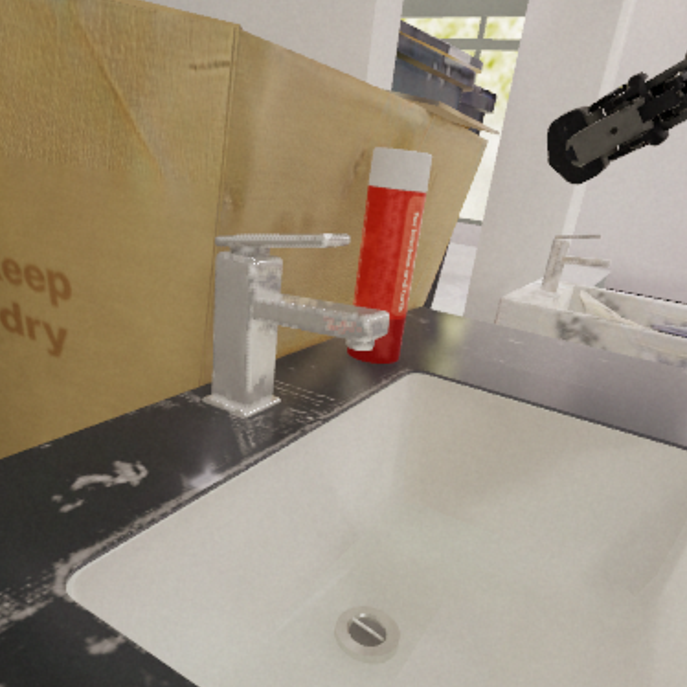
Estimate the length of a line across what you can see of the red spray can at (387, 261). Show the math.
Actual size ≈ 17.8 cm
Opposite edges: (374, 363), (397, 189)
Size in pixels = sqrt((397 - 374)^2 + (363 - 189)^2) = 176 px
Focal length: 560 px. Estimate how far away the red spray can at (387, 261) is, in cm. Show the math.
Distance from the camera = focal length * actual size / size in pixels = 560 * 17.8 / 176 = 56.6 cm
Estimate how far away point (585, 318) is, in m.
1.168
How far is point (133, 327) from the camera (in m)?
0.533
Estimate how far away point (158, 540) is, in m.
0.319
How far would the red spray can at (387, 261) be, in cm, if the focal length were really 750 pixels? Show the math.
Distance from the camera = focal length * actual size / size in pixels = 750 * 17.8 / 176 = 75.9 cm
